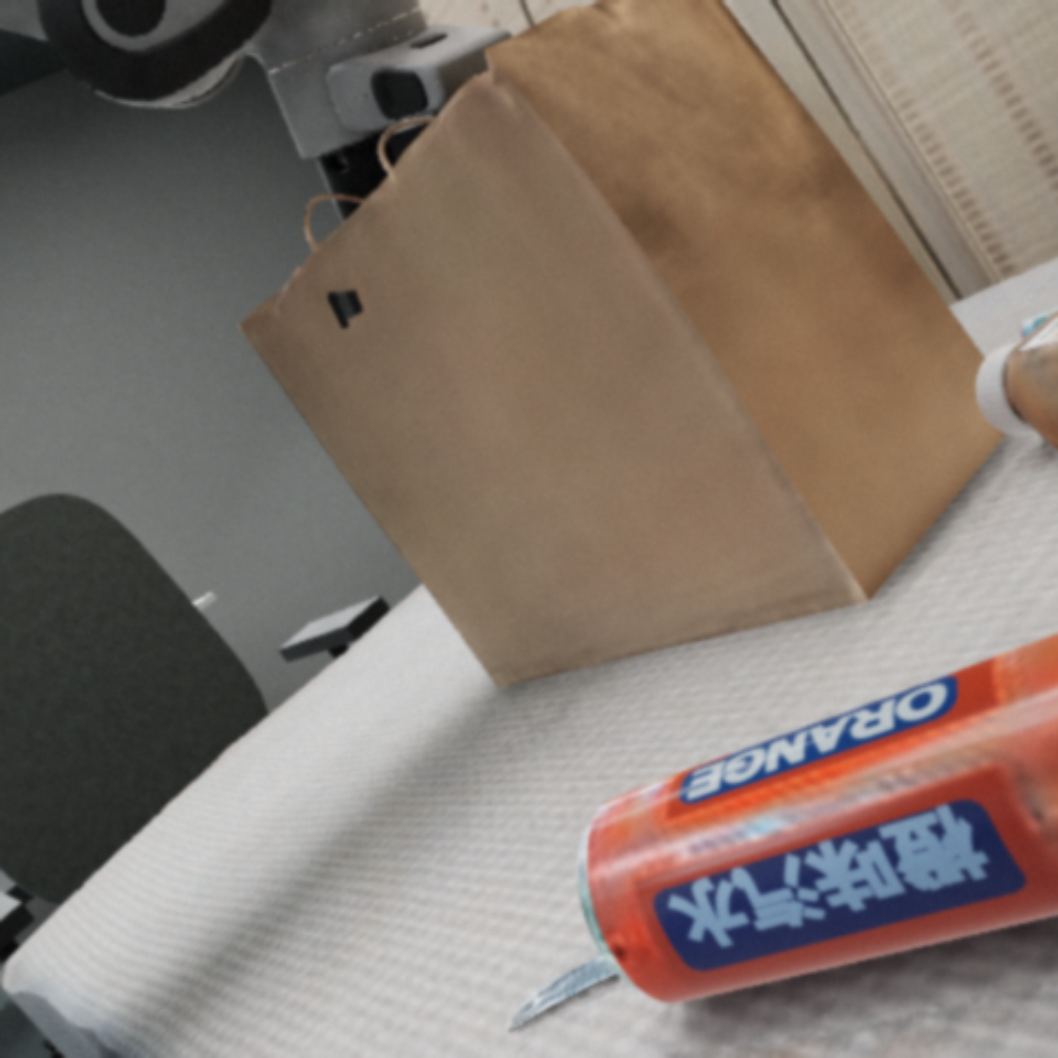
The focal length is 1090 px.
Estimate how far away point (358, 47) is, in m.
0.54
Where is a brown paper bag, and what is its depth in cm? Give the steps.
Location: (543, 347)
Endpoints: (441, 110), (811, 614)
Size in pixels = √((811 - 441)² + (614 - 110)²) = 625 px
Physical size ≈ 26.9 cm
Depth = focal length · physical size / size in pixels = 1090 · 26.9 / 625 = 46.9 cm
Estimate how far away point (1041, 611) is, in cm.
36.1
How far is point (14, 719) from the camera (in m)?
1.59
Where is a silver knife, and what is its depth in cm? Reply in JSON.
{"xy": [567, 984], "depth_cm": 34.2}
